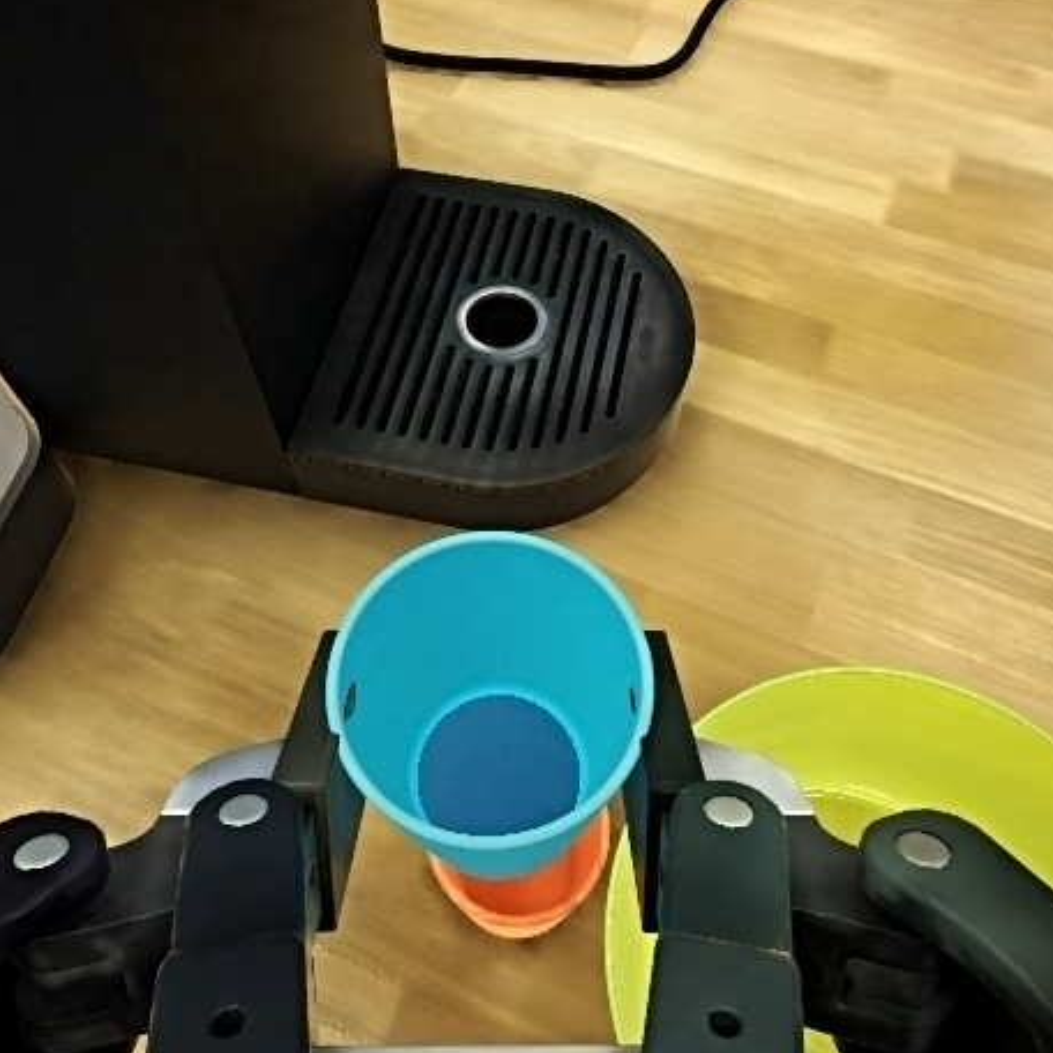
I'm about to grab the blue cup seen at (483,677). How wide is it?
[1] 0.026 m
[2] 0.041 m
2
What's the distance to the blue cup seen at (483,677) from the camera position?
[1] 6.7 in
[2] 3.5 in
1
